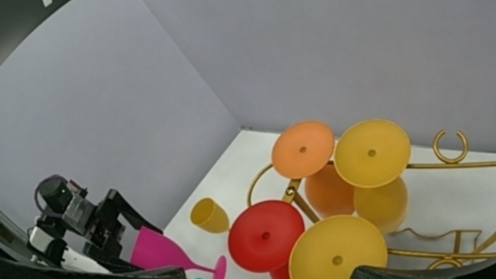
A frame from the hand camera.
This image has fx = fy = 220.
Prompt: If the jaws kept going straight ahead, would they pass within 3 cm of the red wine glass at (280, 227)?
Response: No.

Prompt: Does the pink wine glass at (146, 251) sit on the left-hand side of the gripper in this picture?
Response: Yes.

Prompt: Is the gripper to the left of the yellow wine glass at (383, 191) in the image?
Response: Yes.

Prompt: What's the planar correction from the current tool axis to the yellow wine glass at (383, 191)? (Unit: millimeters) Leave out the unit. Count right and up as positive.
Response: (132, -29)

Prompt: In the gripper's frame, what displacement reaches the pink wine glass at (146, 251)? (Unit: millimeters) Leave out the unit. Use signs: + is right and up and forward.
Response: (-191, -175, 146)

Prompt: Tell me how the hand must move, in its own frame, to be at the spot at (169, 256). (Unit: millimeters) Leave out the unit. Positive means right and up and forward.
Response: (-159, -193, 158)

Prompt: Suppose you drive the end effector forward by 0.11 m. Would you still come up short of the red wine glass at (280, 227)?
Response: No.

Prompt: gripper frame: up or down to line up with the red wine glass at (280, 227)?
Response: down

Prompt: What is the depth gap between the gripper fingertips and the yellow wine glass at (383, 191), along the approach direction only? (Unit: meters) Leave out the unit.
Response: 0.112

